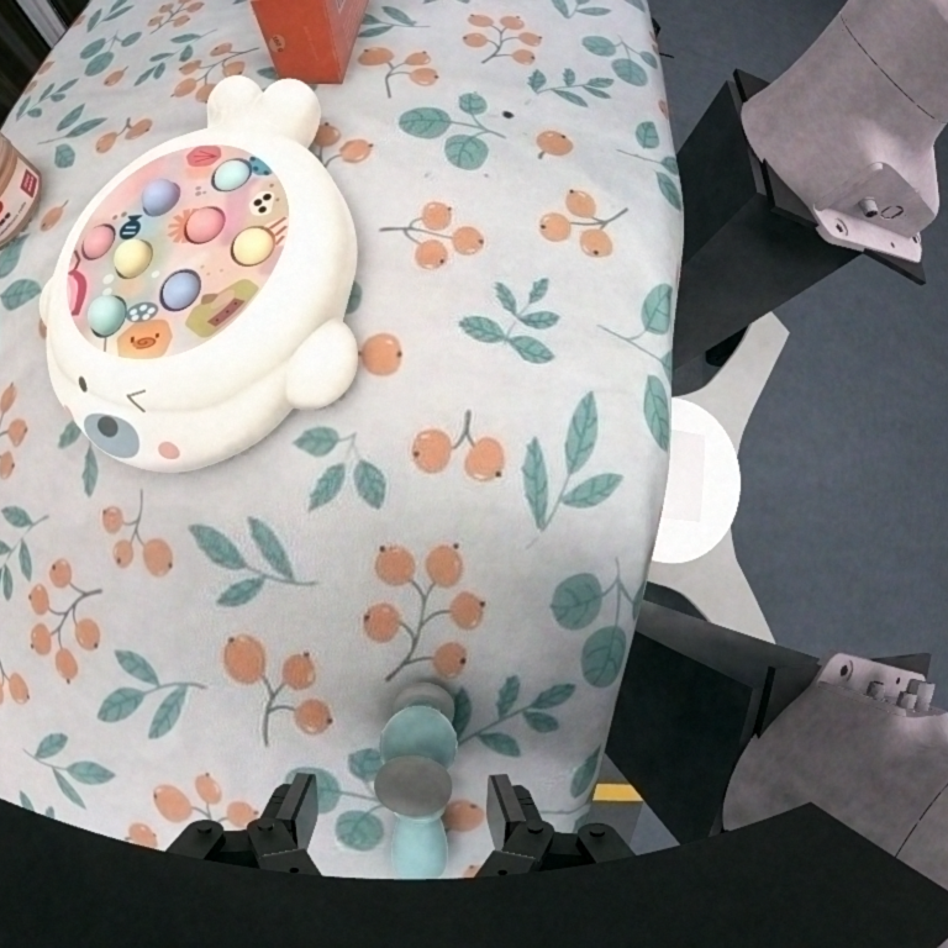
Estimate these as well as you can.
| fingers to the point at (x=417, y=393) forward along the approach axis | 9.2 cm |
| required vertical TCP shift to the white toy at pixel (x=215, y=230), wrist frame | 25.7 cm up |
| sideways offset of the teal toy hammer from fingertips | 0.8 cm to the right |
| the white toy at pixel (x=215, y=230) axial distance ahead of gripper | 4.4 cm |
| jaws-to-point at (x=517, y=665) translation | 6.2 cm to the right, 2.8 cm up, 8.9 cm forward |
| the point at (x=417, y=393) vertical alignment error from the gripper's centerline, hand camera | 17.7 cm up |
